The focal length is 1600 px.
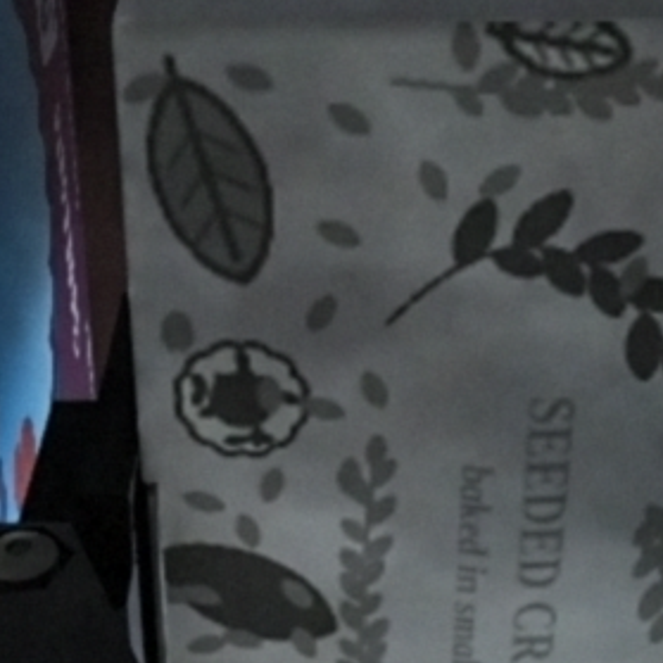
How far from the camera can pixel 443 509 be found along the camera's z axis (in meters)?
0.150

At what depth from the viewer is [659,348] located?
143mm

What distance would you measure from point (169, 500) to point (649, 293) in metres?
0.048

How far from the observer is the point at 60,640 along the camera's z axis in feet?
0.437

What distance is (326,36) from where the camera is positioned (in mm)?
128

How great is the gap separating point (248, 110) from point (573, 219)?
2.9cm

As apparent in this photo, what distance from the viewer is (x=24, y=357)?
27.8 centimetres

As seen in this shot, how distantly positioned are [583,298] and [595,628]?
0.038 meters

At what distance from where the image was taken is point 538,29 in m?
0.128

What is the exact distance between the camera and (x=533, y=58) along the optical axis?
0.423ft

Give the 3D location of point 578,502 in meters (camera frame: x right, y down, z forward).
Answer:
(0.023, 0.016, 0.151)

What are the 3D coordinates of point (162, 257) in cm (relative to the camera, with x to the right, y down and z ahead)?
(-1.4, -0.6, 13.7)

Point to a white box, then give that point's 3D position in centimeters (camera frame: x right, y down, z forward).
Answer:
(578,345), at (2.2, 0.1, 14.2)

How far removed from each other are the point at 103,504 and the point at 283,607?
0.072 feet

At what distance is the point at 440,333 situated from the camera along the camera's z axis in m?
0.141
